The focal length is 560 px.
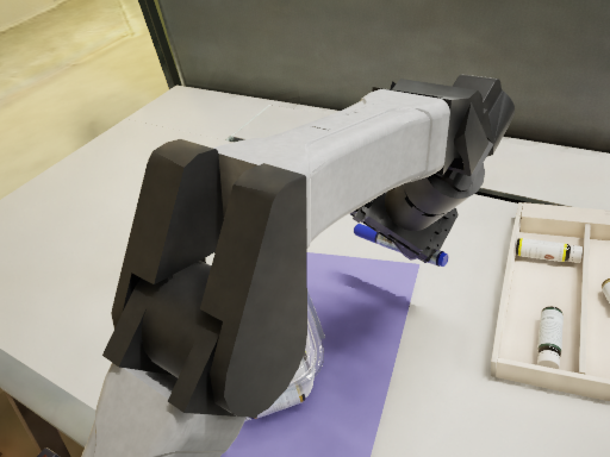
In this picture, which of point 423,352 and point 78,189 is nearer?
point 423,352

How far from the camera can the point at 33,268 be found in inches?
35.89

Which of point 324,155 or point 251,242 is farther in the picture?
point 324,155

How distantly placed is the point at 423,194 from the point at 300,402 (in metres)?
0.276

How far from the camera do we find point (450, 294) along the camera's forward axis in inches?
28.36

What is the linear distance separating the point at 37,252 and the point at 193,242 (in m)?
0.751

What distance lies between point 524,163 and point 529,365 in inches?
16.75

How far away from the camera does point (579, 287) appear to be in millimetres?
692

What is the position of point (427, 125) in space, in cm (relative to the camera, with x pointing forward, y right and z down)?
(38.6, 8.4, -7.1)

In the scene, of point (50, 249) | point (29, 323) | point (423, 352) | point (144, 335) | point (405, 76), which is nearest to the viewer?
point (144, 335)

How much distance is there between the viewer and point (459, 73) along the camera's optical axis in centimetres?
96.2

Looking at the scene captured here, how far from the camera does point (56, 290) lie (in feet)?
2.813

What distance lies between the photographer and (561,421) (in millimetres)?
565

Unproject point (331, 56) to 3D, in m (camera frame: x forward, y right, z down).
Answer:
(1.091, 0.052, -0.335)

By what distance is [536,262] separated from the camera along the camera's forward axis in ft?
2.417

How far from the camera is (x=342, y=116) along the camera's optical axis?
36.2cm

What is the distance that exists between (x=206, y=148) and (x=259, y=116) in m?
0.926
